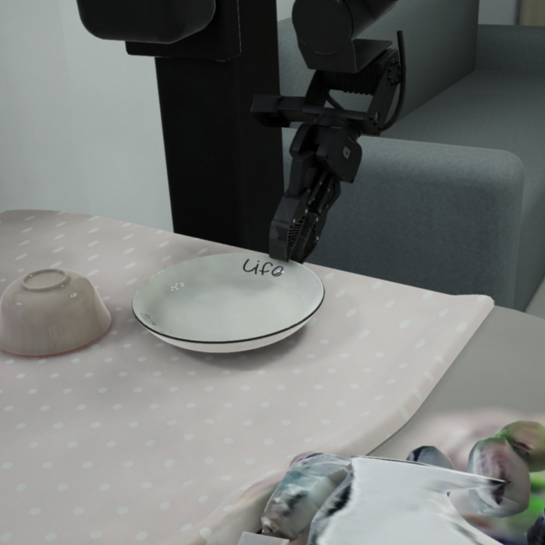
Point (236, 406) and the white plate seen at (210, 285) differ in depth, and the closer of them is point (236, 406).
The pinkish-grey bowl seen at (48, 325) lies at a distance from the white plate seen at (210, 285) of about 201 millimeters.
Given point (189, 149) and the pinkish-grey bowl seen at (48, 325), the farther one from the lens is point (189, 149).
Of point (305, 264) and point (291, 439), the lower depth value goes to point (291, 439).
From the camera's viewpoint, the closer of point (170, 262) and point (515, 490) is point (515, 490).
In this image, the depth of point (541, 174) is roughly 2367 millimeters.
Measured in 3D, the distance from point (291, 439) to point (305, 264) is 352 millimeters.
